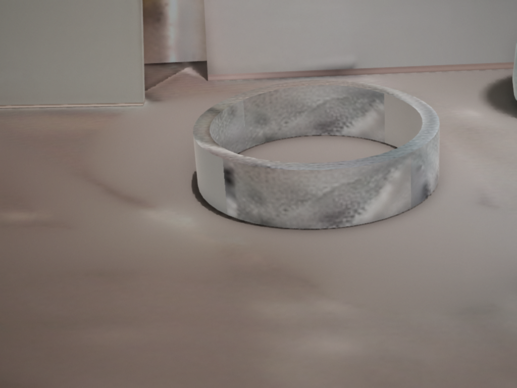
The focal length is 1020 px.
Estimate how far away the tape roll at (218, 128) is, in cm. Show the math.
Actual span ≈ 8.5 cm
Edges: (194, 154), (439, 154)
Span in the image = 439 − 194 = 245 px
Depth = focal length × actual span / span in the image = 1020 × 8.5 / 245 = 35.4 cm
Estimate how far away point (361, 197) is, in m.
0.337
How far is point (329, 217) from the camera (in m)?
0.338
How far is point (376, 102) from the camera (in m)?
0.398
